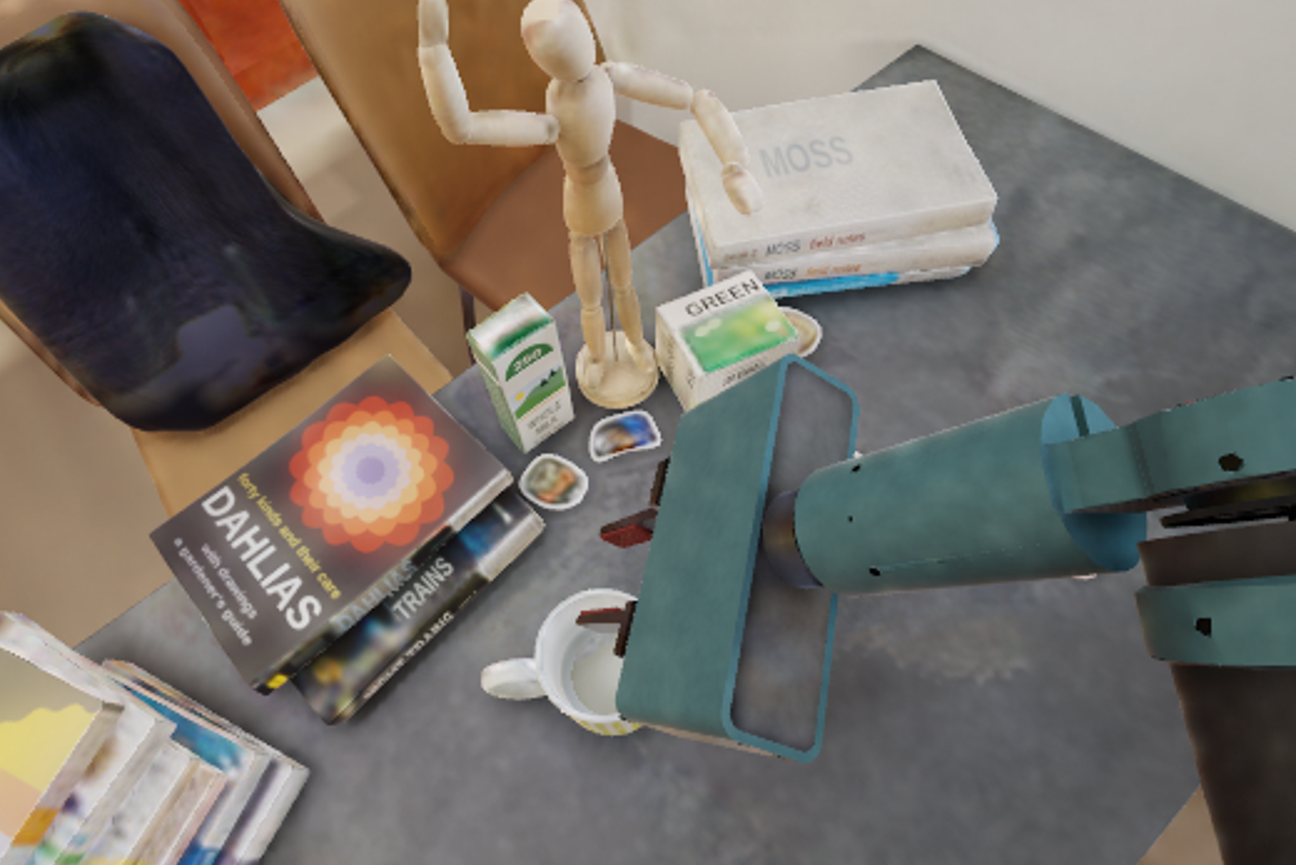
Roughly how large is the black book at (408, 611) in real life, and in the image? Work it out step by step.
True size ≈ 20.8 cm
Edges: (311, 706), (524, 501)
Size in pixels = √((524 - 311)² + (706 - 501)²) = 296 px
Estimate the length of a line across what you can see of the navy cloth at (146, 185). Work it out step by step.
True size ≈ 32.4 cm
Edges: (16, 316), (217, 114)
Size in pixels = √((217 - 16)² + (316 - 114)²) = 285 px
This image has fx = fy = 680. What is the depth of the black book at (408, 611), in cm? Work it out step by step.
Depth = focal length × true size / size in pixels = 680 × 20.8 / 296 = 47.8 cm
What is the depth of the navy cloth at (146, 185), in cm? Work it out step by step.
Depth = focal length × true size / size in pixels = 680 × 32.4 / 285 = 77.3 cm
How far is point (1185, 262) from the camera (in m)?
0.588
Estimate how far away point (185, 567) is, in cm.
50.2
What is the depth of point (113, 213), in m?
0.779
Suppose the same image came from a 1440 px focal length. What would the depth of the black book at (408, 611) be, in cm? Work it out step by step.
Depth = focal length × true size / size in pixels = 1440 × 20.8 / 296 = 101.2 cm
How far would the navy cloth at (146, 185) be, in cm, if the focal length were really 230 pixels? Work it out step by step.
Depth = focal length × true size / size in pixels = 230 × 32.4 / 285 = 26.1 cm
